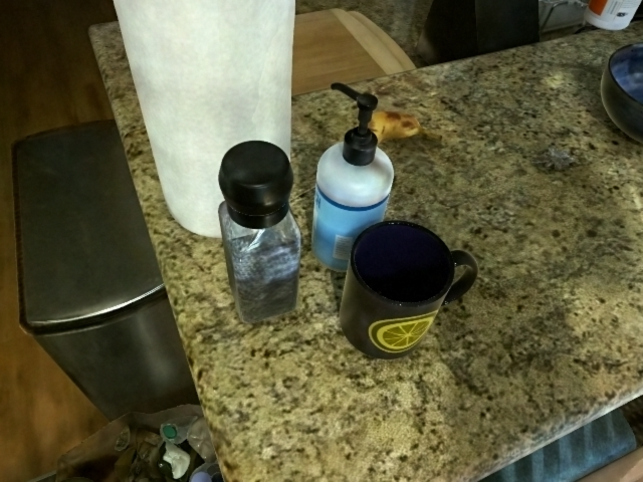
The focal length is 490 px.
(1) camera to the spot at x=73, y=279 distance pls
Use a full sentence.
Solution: The range from the camera to the spot at x=73, y=279 is 82.4cm.
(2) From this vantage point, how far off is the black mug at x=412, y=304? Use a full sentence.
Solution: The camera sees the black mug at x=412, y=304 at a depth of 36.5cm.
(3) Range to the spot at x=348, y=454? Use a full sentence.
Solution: The camera is separated from the spot at x=348, y=454 by 39.2cm.
